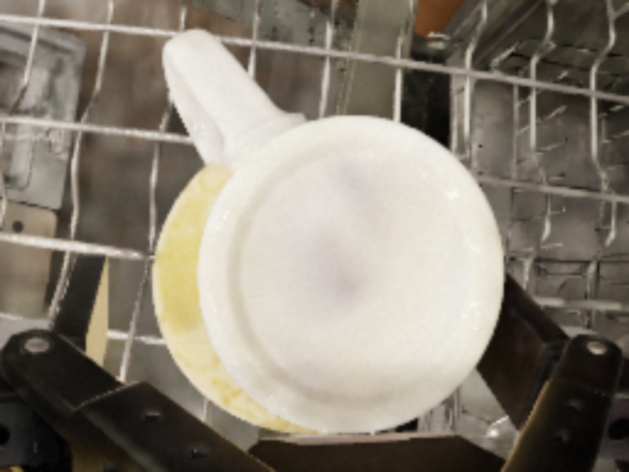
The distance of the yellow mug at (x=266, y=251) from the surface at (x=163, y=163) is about 33.6 cm.
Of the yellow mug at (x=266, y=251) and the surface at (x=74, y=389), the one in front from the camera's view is the surface at (x=74, y=389).
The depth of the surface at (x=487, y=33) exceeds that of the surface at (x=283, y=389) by 46.1 cm.
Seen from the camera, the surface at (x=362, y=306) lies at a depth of 13.8 cm.
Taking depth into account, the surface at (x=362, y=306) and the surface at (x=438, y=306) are 1.6 cm apart.
